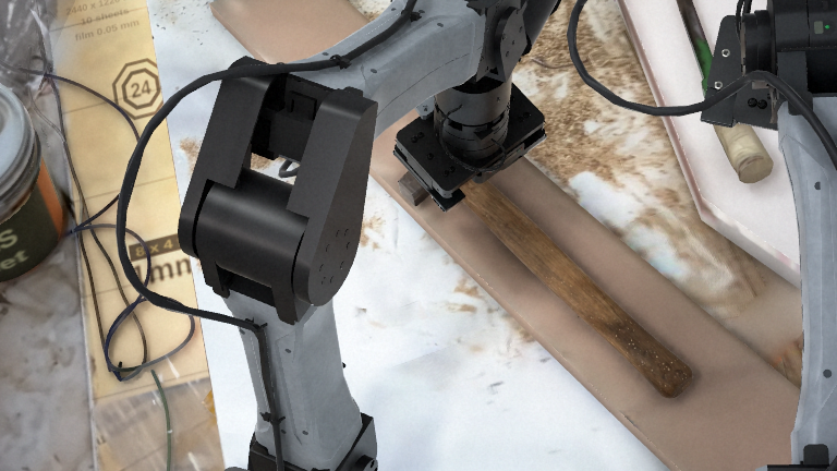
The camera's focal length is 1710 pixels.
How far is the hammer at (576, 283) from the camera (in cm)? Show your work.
True size: about 2.9 cm
Edge pixels: (561, 300), (586, 274)
Apparent size = sqrt((586 - 561)^2 + (300 - 274)^2) = 36 px
Distance from the camera = focal length * true size / apparent size = 1710 * 2.9 / 36 = 137.8 cm
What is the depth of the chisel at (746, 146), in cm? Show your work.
True size: about 2.9 cm
Edge pixels: (727, 157), (759, 139)
Apparent size = sqrt((759 - 727)^2 + (157 - 139)^2) = 37 px
Distance from the camera = focal length * true size / apparent size = 1710 * 2.9 / 37 = 134.0 cm
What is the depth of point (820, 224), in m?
0.83
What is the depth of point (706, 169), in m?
1.41
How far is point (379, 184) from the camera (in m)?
1.49
